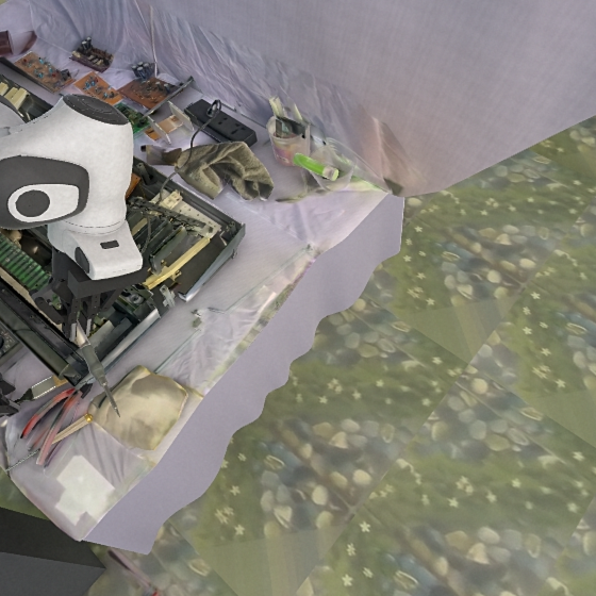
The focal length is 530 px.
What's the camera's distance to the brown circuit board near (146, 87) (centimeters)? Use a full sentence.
From the lens, the brown circuit board near (146, 87) is about 122.5 cm away.
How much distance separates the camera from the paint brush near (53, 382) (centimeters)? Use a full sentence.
The paint brush near (53, 382) sits 86.8 cm from the camera.
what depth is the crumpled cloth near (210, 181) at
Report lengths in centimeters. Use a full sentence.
The crumpled cloth near (210, 181) has a depth from the camera of 103.6 cm.
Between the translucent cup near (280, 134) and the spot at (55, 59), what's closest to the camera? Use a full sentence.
Of the two, the translucent cup near (280, 134) and the spot at (55, 59), the one nearest the camera is the translucent cup near (280, 134).
